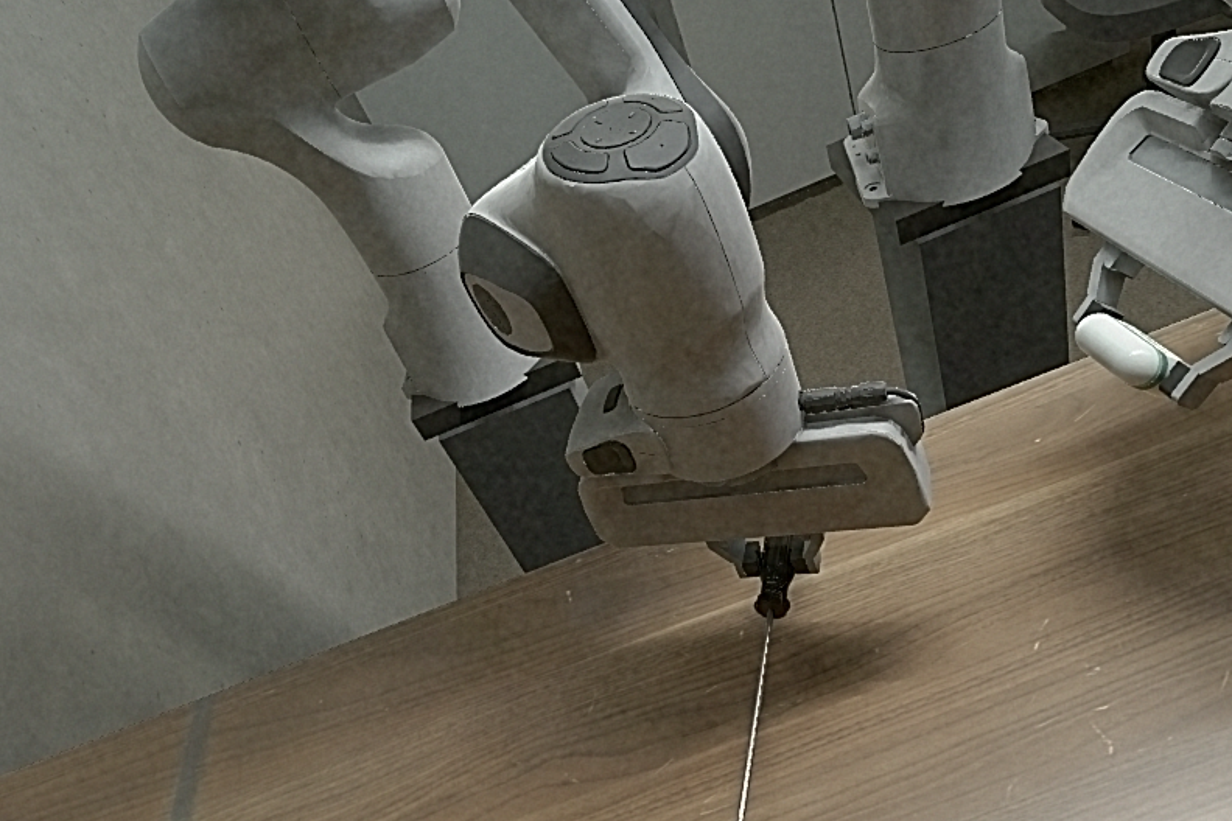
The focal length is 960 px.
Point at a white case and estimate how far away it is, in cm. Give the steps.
Location: (1116, 342)
Edges: (1081, 321), (1163, 378)
Apparent span = √((1163 - 1081)² + (378 - 321)²) = 100 px
Actual span ≈ 5.4 cm
Depth = focal length × actual span / apparent span = 960 × 5.4 / 100 = 51.8 cm
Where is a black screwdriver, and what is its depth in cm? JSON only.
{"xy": [773, 597], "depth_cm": 57.3}
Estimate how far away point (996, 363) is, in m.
1.01
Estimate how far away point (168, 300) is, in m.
1.40
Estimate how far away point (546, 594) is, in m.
0.74
